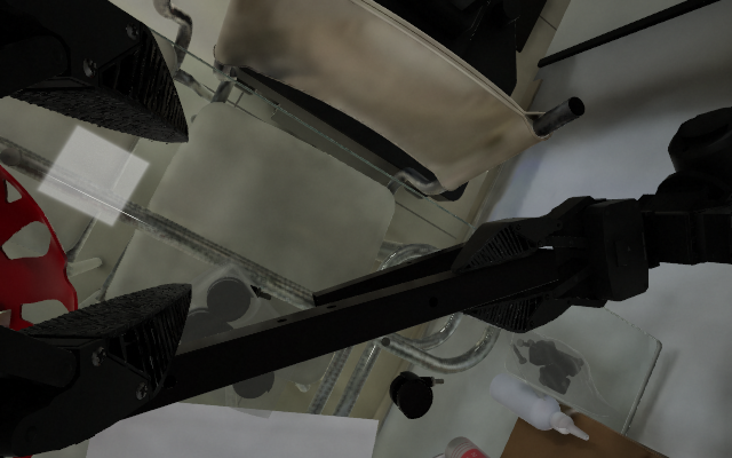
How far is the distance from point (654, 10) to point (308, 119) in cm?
86.5

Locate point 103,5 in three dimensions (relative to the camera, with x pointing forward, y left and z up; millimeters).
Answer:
(124, 68, 58)

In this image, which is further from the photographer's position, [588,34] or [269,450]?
[588,34]

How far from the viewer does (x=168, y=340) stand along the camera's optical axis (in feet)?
0.522

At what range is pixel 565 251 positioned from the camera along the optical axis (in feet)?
1.346

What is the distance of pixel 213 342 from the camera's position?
27.0 centimetres

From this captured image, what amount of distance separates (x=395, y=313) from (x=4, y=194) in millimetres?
314

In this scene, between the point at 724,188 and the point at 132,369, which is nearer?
the point at 132,369

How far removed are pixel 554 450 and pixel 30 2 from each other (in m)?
0.611

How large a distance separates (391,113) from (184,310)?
0.471 meters

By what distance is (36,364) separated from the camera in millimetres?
101

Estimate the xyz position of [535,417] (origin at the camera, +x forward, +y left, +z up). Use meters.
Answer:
(0.522, -0.186, -0.206)

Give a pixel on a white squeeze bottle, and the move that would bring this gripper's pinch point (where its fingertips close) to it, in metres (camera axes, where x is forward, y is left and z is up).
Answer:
(510, 393), offset (0.369, -0.246, -0.201)

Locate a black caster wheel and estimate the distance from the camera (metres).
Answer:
[419, 392], 0.535 metres

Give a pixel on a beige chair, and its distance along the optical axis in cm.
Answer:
(446, 132), 59.4 cm

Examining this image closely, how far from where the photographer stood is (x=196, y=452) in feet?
1.624

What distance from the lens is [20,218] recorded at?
0.377 m

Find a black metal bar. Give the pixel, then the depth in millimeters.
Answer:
(278, 336), 281 millimeters

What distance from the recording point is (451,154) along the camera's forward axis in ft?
2.059

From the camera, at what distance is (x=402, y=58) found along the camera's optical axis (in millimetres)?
516

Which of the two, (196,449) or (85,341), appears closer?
(85,341)
